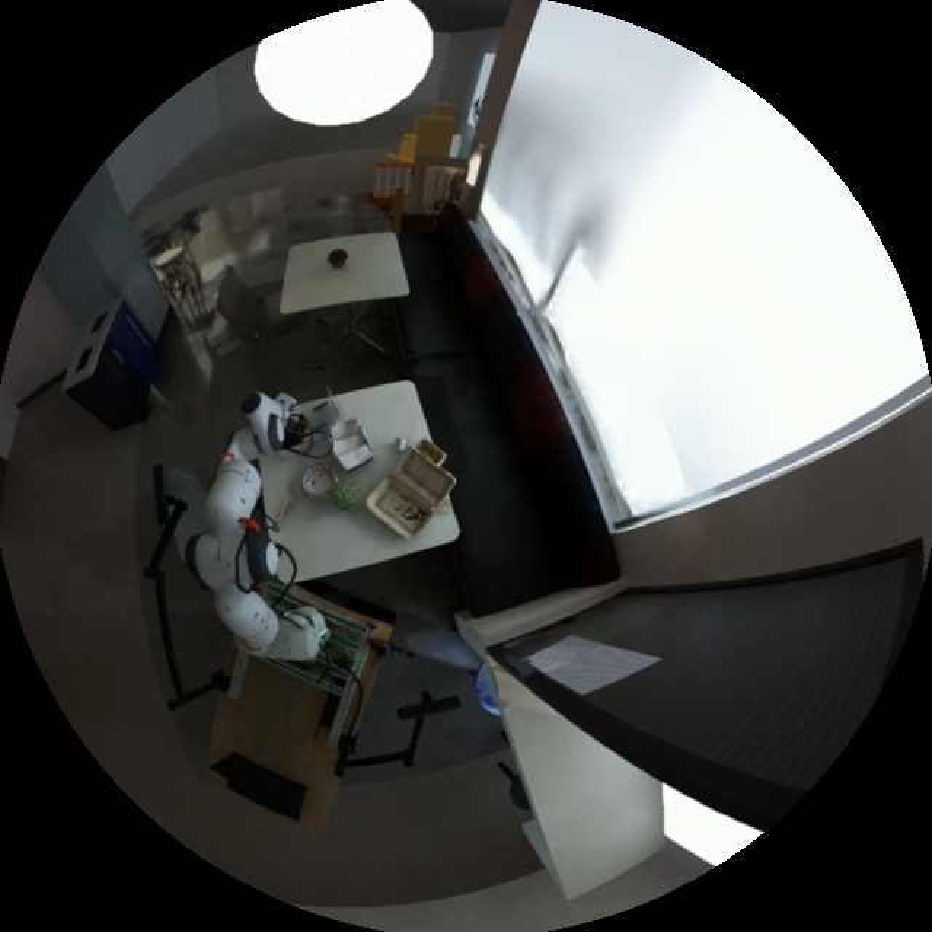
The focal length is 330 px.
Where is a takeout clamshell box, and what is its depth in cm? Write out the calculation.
Pixel: (427, 484)
Edge pixels: (387, 524), (432, 463)
Size in pixels = √((432 - 387)² + (524 - 463)²) = 76 px
Real size ≈ 29.0 cm
Distance from the camera = focal length × real size / size in pixels = 330 × 29.0 / 76 = 125.9 cm
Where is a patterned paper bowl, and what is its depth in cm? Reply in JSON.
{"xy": [315, 492], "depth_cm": 121.3}
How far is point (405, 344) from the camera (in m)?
1.849
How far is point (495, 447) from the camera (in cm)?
171.9
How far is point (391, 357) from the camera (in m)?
2.355
